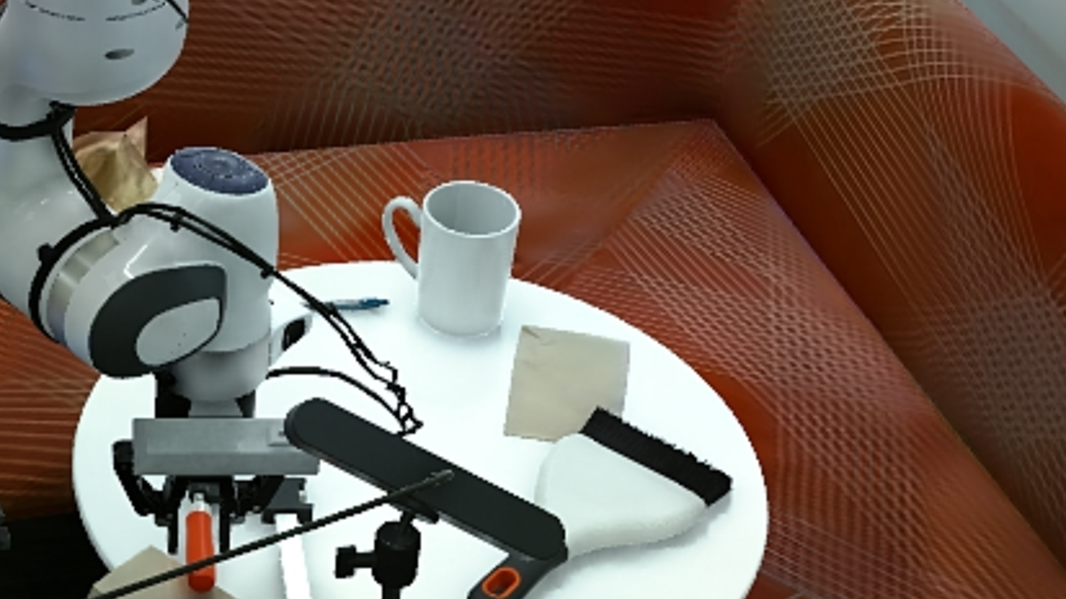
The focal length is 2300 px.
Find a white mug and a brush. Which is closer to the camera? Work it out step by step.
White mug: at (455, 225), depth ~ 217.7 cm
Brush: at (625, 502), depth ~ 196.8 cm
Comparison: 196.8 < 217.7
Answer: brush
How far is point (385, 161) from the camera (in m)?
2.912
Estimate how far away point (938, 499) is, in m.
2.528
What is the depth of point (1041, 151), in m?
2.486
